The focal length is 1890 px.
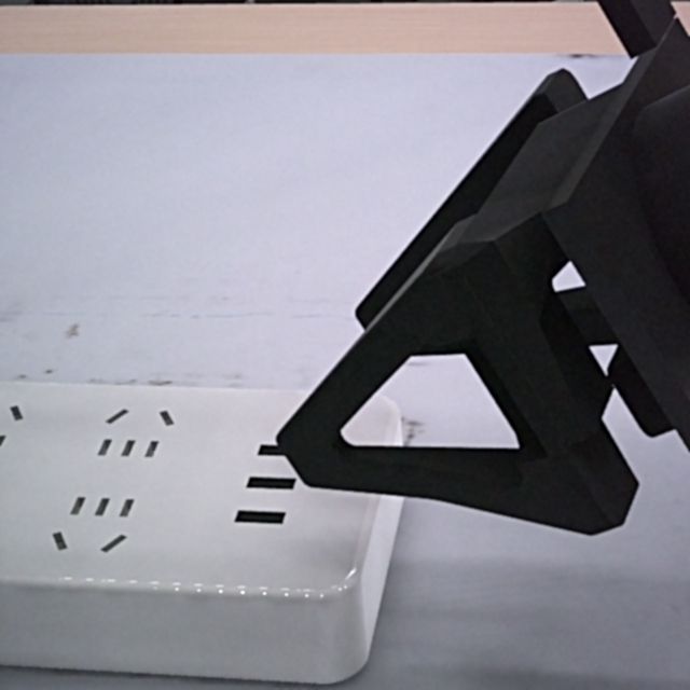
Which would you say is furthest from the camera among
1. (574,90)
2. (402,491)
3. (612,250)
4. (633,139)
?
(574,90)

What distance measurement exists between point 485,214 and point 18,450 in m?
0.175

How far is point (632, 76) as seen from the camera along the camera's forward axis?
1.319 feet

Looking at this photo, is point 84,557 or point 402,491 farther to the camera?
point 84,557

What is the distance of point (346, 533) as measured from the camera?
45.6 centimetres

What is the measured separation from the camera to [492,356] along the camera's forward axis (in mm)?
367

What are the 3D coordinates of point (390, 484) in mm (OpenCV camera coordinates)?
(10, 30, 411)

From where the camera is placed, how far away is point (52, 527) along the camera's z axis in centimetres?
46.6

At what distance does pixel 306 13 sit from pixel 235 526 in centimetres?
43.7

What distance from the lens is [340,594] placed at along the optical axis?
1.437 ft

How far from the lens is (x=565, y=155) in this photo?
38.8cm

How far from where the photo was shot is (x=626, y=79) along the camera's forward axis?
1.320 ft

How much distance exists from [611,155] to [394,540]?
158mm

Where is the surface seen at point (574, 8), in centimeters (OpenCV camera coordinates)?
(10.1, -14.9, 83.5)

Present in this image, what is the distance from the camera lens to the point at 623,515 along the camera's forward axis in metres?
0.382

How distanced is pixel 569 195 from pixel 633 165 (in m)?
0.034

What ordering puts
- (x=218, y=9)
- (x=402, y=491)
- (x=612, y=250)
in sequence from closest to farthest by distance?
(x=612, y=250)
(x=402, y=491)
(x=218, y=9)

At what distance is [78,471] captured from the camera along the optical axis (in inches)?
19.11

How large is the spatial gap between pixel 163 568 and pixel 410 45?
41.3 centimetres

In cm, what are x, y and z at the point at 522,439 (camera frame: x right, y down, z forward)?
(3.6, 1.9, 38.5)

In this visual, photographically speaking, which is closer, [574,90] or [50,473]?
[574,90]

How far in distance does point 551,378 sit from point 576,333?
0.70 inches

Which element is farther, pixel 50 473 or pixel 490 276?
pixel 50 473
